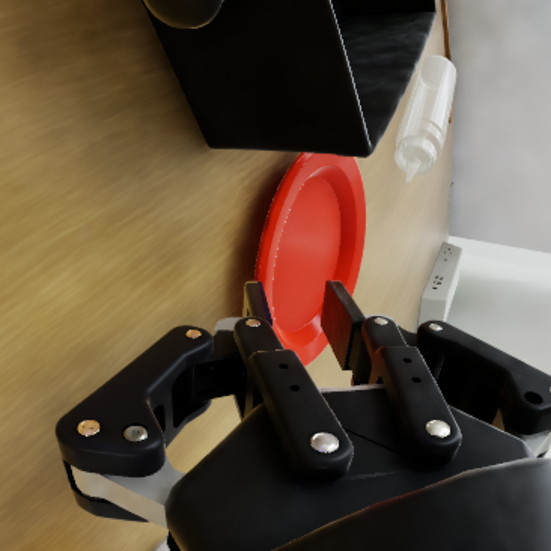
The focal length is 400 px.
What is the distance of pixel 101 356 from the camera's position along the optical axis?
0.422ft

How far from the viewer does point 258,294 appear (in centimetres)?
15.5

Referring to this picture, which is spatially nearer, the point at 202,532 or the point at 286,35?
the point at 202,532

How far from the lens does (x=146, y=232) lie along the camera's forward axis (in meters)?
0.134

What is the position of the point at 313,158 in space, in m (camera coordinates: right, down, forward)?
(0.020, -0.058, 0.196)

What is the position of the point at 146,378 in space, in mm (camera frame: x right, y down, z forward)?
(-31, 26, 94)

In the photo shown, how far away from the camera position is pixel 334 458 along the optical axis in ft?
0.226

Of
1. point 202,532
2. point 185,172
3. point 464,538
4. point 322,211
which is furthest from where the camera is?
point 322,211

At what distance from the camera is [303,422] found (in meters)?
0.078

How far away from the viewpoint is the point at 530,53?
56.0 centimetres

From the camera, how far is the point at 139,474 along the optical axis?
73 millimetres

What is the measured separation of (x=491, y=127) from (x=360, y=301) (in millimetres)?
574

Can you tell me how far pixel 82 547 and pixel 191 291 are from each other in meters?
0.129

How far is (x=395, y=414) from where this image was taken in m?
0.089

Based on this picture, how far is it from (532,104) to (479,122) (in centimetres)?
11.9

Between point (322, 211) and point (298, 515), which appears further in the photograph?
point (322, 211)

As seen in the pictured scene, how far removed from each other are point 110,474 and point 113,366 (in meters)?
0.067
